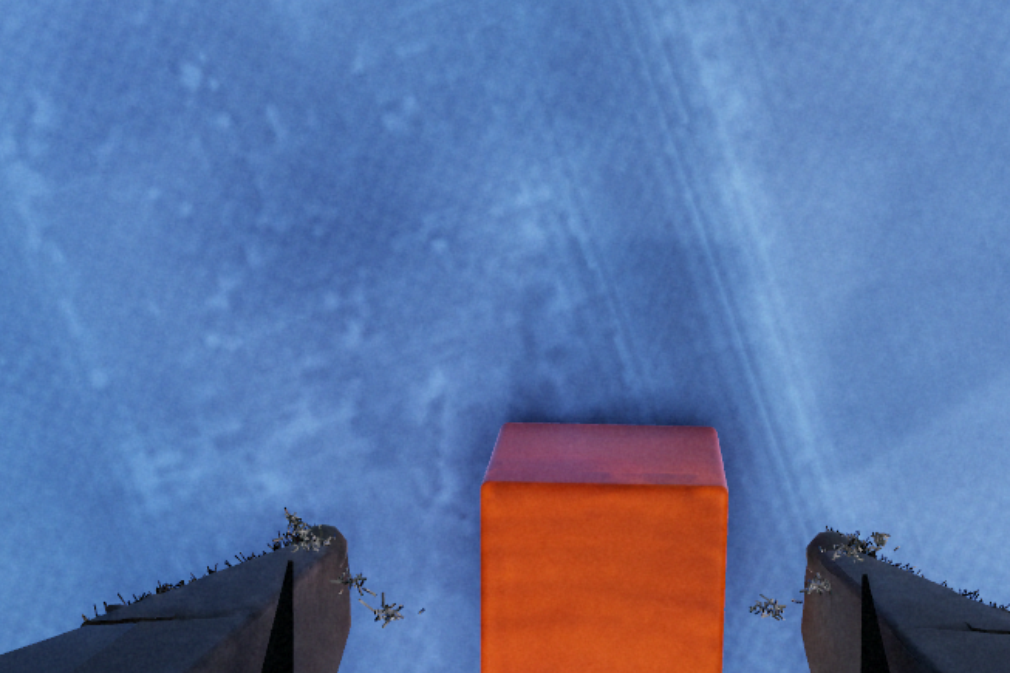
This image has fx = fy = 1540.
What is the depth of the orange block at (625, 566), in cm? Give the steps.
True size ≈ 2.5 cm
Edges: (481, 564), (725, 569)
Size in the image = √((725 − 481)² + (569 − 564)²) = 244 px
Distance = focal length × true size / size in the image = 1540 × 2.5 / 244 = 15.8 cm
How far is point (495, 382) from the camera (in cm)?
17.9
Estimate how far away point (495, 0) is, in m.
0.17
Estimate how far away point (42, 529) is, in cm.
18.3
